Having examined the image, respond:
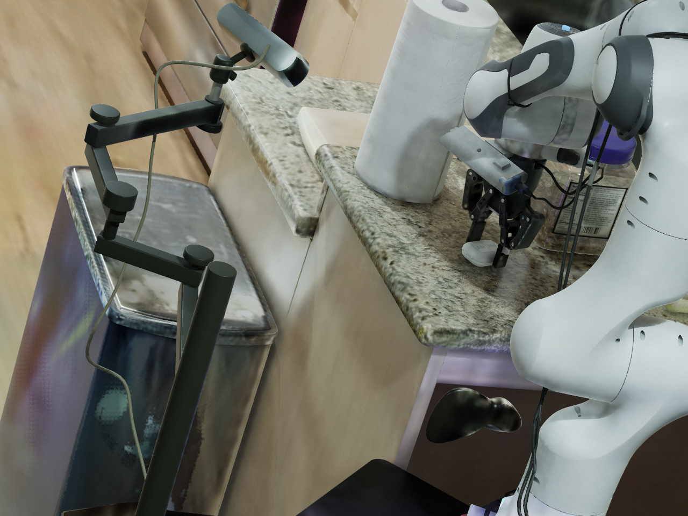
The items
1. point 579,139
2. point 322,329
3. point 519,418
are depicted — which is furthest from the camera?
point 322,329

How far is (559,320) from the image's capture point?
285.1 cm

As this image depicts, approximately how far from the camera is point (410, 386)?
330.8cm

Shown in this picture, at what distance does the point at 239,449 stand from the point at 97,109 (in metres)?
1.092

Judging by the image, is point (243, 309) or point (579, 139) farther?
point (243, 309)

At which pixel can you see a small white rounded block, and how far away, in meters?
(487, 249), 3.406 meters

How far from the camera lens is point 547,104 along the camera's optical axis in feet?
10.376

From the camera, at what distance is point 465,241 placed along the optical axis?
11.349ft

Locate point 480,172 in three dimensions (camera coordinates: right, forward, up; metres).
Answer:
(0.181, 3.265, 0.113)

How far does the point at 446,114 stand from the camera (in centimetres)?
346.0

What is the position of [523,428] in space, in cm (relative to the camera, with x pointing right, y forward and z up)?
(28.9, 398.3, -27.4)

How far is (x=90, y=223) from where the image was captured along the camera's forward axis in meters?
3.855

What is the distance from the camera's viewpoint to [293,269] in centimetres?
372.5

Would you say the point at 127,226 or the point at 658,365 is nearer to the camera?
the point at 658,365

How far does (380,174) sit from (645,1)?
0.691 metres

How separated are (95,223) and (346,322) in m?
0.537

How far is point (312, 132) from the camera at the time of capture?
3849 mm

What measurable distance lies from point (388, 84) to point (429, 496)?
593mm
